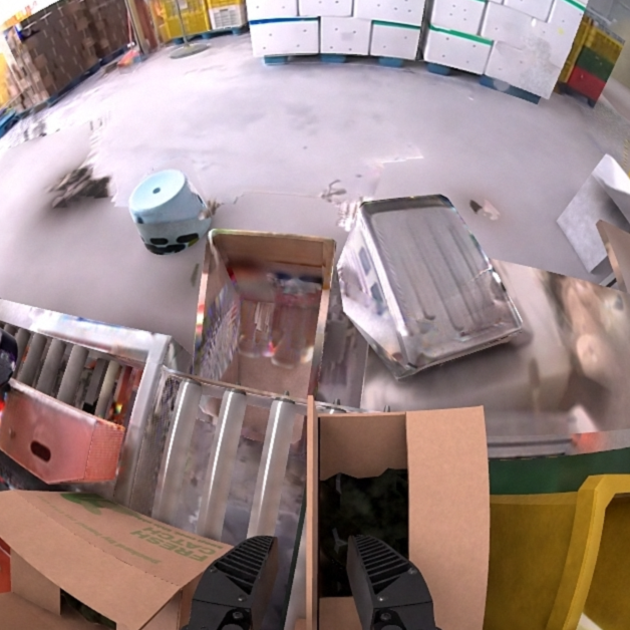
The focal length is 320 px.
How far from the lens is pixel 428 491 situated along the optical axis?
0.16 metres

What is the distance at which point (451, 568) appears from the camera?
13.5 centimetres

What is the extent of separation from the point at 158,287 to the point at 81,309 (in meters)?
0.36

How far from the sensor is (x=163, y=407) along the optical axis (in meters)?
0.33

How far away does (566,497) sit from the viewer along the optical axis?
0.19 meters

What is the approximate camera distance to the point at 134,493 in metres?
0.27

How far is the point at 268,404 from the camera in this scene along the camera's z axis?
1.212 feet

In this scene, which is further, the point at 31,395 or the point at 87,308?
the point at 87,308

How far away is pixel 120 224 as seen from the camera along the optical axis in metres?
1.19

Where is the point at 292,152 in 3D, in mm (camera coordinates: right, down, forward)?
(-106, -761, 1352)

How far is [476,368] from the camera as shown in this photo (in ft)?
1.72

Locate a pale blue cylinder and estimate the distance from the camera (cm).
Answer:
(182, 209), 98.4 cm

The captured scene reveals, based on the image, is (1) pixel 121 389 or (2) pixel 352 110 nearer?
(1) pixel 121 389

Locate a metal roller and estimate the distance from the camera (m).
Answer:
(168, 487), 0.267 m

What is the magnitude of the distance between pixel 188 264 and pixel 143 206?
269 mm

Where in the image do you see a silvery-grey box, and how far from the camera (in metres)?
(426, 271), 0.527 metres

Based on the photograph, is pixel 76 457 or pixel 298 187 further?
pixel 298 187

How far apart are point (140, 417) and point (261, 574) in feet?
0.87

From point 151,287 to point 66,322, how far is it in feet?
2.37

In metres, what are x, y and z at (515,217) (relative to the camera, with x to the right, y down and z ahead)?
(0.899, -0.450, 1.184)
